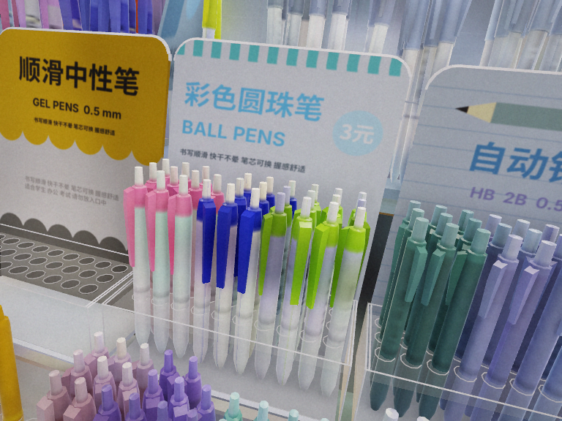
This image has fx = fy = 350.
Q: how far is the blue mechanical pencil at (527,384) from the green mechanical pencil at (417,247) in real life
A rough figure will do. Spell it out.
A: Eleven centimetres
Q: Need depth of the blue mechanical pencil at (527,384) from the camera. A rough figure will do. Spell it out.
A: Twenty centimetres
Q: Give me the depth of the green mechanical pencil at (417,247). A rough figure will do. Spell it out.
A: Twenty centimetres
